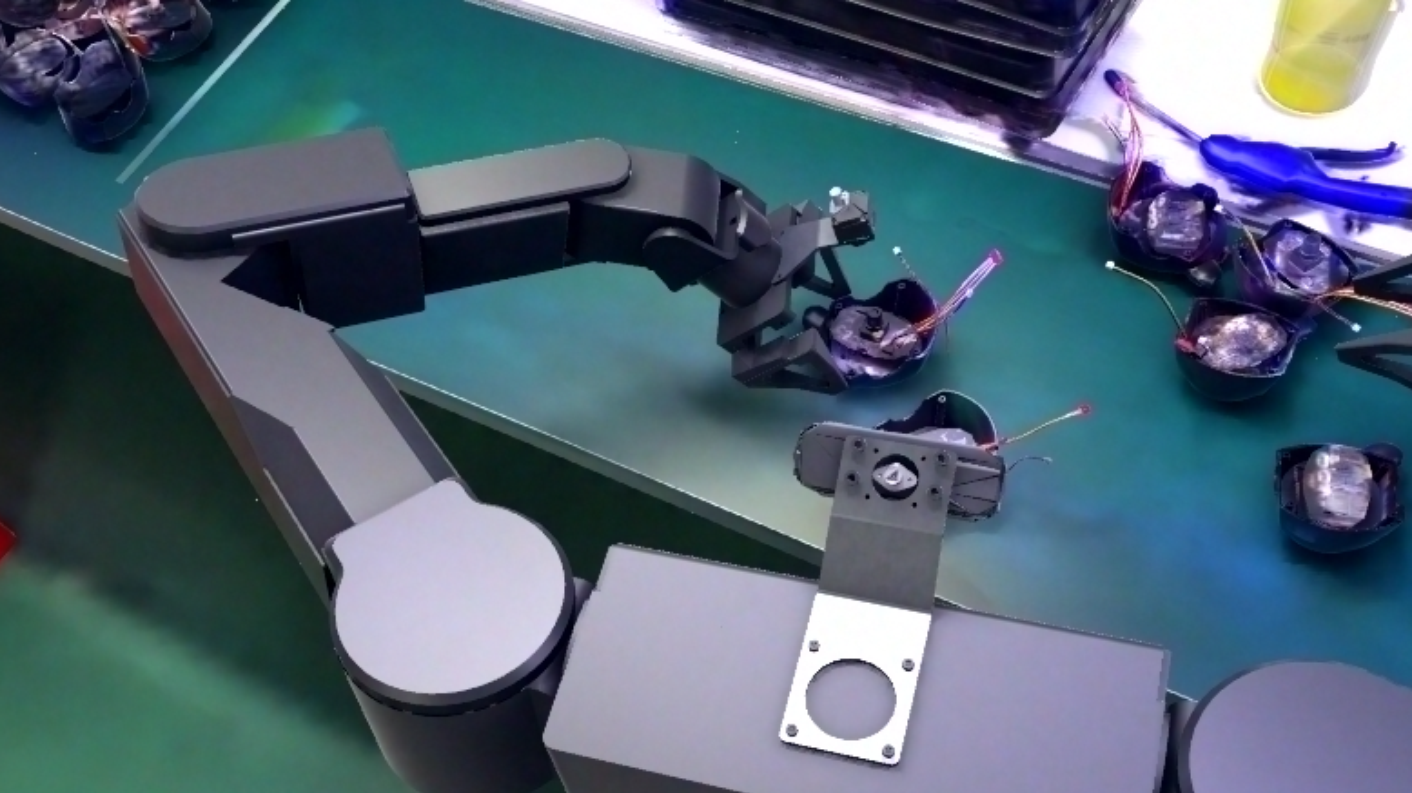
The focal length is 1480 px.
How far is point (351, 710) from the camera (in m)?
1.920
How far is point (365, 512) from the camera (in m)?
0.769
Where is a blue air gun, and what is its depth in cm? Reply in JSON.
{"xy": [1282, 173], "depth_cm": 113.7}
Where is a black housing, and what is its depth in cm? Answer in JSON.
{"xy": [1356, 492], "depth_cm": 99.5}
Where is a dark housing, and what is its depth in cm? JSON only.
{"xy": [118, 71], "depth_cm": 138.7}
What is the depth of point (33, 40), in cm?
144.3
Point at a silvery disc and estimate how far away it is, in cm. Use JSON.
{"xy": [873, 336], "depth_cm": 110.7}
